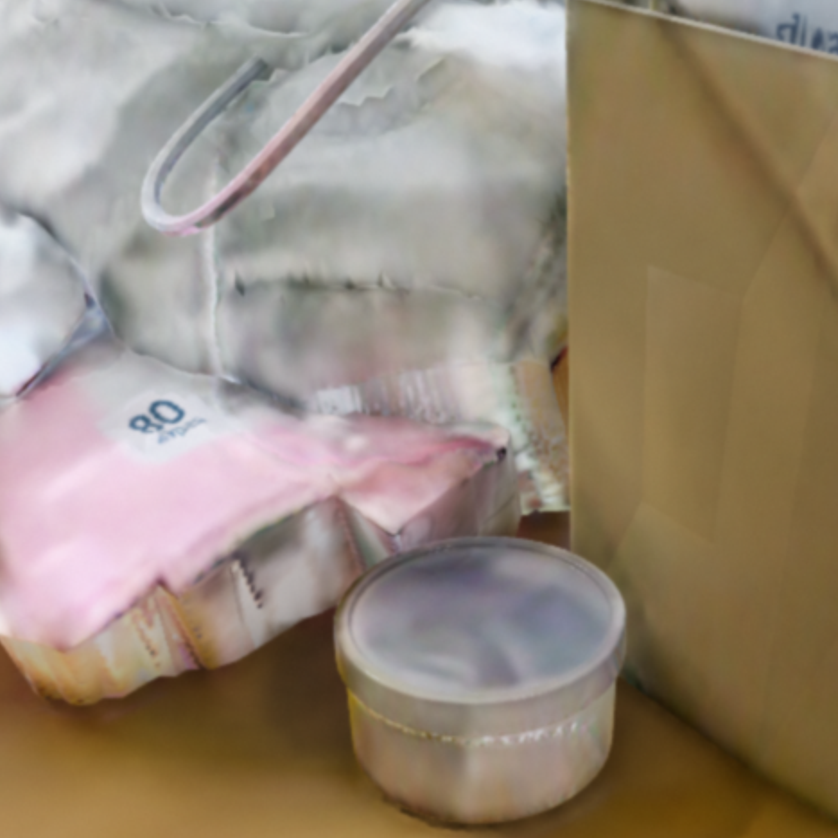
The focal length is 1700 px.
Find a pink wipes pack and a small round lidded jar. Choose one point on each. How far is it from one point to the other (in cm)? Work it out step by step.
Pink wipes pack: at (255, 515), depth ≈ 36.7 cm
Small round lidded jar: at (449, 763), depth ≈ 34.5 cm
Gap in the image plane ≈ 6.6 cm
Depth gap = 36.7 - 34.5 = 2.2 cm
Total distance = sqrt(gap in the image plane^2 + depth gap^2) = sqrt(6.6^2 + 2.2^2) = 7.0 cm
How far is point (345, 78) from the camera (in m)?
0.284
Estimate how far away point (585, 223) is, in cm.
35.6
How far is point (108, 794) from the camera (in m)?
0.362
